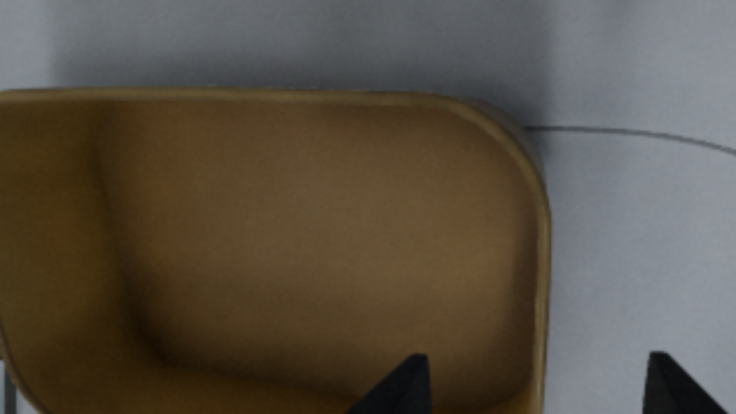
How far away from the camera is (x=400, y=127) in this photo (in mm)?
183

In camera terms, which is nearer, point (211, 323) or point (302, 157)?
point (302, 157)

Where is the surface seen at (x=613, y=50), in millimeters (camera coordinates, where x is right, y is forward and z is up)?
(66, 154, 42)

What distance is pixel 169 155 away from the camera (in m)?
0.222

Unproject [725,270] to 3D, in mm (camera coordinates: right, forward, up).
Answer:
(101, 155, -18)

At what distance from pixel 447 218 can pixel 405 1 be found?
64 millimetres

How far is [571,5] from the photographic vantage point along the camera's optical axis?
6.16 inches

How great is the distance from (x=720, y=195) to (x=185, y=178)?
0.169 meters

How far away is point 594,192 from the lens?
0.547 ft

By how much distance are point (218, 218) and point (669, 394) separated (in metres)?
0.168

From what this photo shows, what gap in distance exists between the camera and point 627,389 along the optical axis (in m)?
0.178

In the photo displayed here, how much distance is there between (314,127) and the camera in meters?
0.195

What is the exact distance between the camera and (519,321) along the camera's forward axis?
0.182m

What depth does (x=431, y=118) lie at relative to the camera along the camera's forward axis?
17.8 centimetres

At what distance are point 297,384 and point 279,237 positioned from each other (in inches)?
2.16

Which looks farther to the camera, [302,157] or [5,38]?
[5,38]
